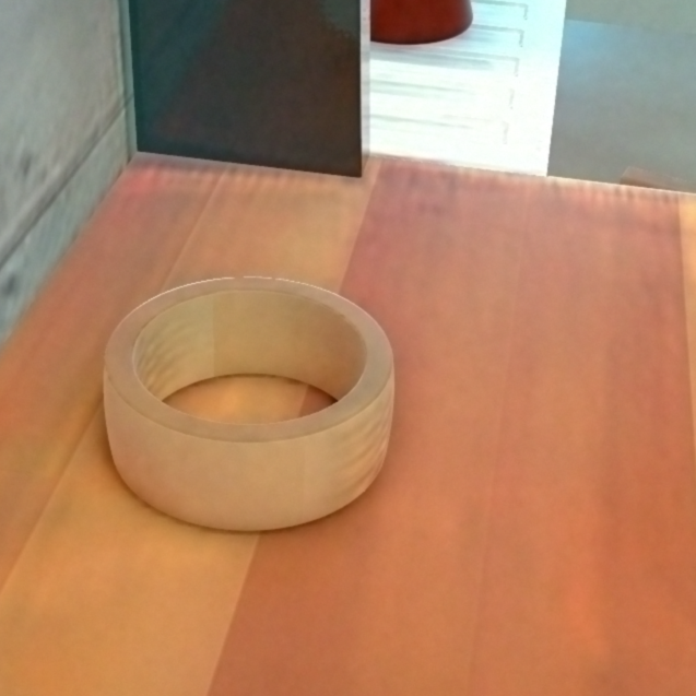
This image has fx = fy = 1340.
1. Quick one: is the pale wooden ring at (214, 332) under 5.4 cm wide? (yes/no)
yes
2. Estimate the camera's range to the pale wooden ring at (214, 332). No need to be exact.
20 cm
